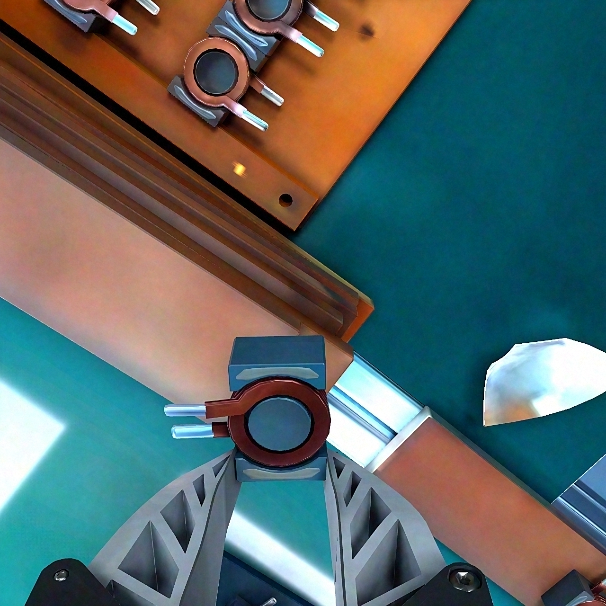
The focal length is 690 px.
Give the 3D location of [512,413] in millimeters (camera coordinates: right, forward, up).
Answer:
(91, 298, -48)

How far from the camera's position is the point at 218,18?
0.249 metres

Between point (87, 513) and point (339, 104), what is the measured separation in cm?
23.8

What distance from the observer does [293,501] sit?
34.3 cm

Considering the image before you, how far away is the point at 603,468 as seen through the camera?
116.8 cm

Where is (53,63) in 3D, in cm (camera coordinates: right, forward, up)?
(-10.3, 28.3, 9.9)

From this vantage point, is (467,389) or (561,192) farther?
(467,389)

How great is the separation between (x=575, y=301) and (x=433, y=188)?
0.082 metres

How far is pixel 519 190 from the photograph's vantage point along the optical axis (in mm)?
290

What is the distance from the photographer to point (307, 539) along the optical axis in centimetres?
35.0

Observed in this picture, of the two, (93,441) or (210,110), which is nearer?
(210,110)

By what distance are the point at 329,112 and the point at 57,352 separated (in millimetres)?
169

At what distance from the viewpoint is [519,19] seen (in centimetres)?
27.0

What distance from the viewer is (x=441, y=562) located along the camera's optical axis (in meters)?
0.131

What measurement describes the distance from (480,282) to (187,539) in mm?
190

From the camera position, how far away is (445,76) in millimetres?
278

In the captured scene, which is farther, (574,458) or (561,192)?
(574,458)
